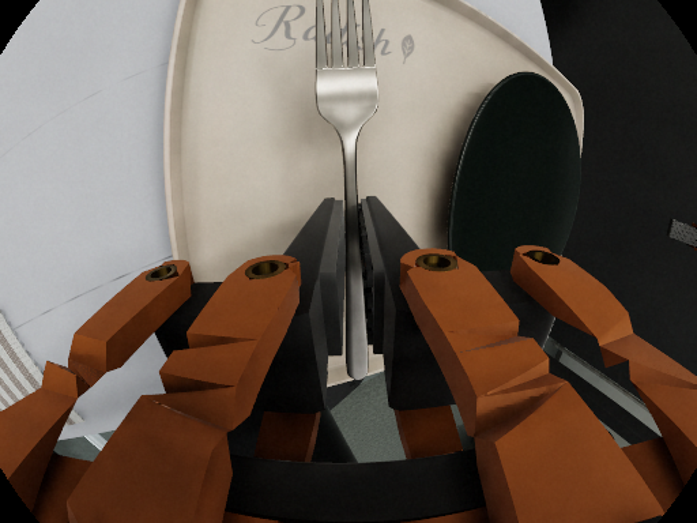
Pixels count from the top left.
Does the camera see point (x=663, y=275) from a shorter distance than the silver metal fork at (x=345, y=100)?
=> Nope.
Determine whether point (x=424, y=275) or point (x=577, y=384) is closer to the camera.
=> Point (x=424, y=275).
Say the depth of point (x=143, y=131).
=> 3.7 inches.
What's the distance from my viewpoint to point (x=426, y=207)?
=> 6.7 inches.
How far does the camera sit from point (x=586, y=395)?
=> 28.5 inches.
How far off is point (x=80, y=109) from whoever took this picture?
=> 2.9 inches.
Give an estimate of the distance between point (x=577, y=384) and the silver metal fork at (x=345, y=100).
=> 50.5 inches.
